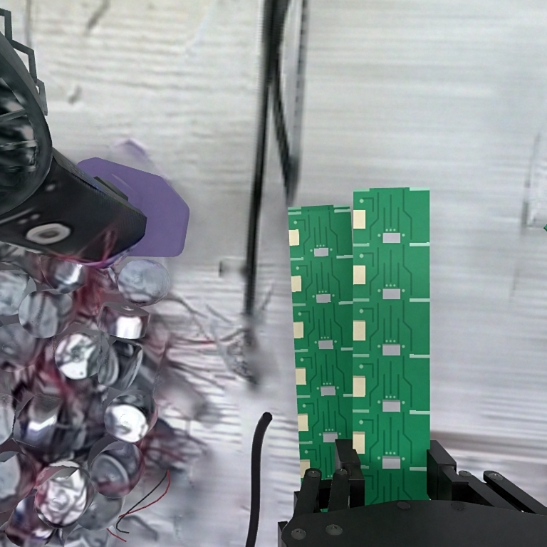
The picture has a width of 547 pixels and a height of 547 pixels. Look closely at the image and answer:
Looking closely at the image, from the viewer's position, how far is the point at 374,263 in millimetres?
178

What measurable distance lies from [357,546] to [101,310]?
0.157 m

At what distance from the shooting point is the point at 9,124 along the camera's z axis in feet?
0.367

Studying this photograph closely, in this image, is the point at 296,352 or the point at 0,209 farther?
the point at 296,352

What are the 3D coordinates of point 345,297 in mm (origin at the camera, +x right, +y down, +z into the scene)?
(35, 12, 212)

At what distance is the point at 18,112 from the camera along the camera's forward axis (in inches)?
3.85

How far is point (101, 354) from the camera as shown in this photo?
0.721 ft

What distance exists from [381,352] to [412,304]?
23mm

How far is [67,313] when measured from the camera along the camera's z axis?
8.66 inches

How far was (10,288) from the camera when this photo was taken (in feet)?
0.740

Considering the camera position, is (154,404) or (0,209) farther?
(154,404)

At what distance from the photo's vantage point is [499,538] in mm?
115

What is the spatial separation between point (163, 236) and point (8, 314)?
9.0 cm

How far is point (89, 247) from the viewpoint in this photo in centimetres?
19.2

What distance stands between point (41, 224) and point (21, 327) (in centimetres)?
9.3

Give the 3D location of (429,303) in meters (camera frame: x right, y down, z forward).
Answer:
(0.063, 0.012, 0.176)

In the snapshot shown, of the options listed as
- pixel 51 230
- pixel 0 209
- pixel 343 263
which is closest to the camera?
pixel 0 209
